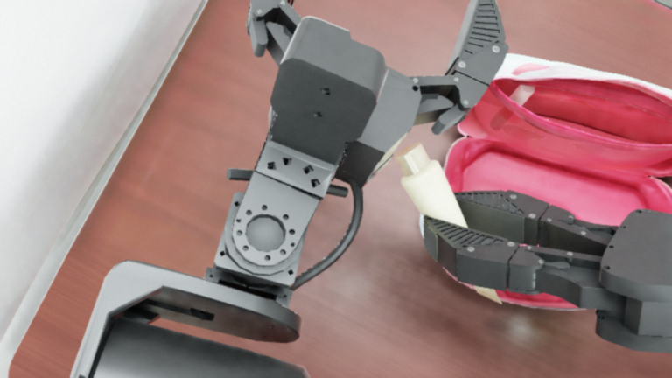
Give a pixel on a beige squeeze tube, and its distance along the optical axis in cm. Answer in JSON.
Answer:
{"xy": [428, 192], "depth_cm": 57.3}

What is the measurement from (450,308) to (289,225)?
14.83 inches

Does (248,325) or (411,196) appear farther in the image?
(411,196)

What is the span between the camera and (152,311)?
1.497 ft

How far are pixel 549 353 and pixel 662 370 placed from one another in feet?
0.341

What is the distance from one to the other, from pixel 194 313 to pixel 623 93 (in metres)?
0.409

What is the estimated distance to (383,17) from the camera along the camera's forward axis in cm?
79.0

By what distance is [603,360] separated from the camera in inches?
29.08

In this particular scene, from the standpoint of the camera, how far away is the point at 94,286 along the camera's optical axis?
0.762 metres

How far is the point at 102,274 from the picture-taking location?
0.763 m

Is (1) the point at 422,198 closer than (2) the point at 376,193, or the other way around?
(1) the point at 422,198

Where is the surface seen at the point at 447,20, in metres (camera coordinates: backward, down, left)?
(-0.787, -0.166, -0.110)

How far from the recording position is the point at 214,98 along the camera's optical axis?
30.85 inches

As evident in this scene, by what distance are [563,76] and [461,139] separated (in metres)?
0.135

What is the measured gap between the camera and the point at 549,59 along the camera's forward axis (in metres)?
0.779

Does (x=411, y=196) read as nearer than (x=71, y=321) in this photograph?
Yes

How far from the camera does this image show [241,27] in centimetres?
79.3

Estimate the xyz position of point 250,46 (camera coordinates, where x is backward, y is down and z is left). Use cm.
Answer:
(-79.0, -14.1, 8.4)
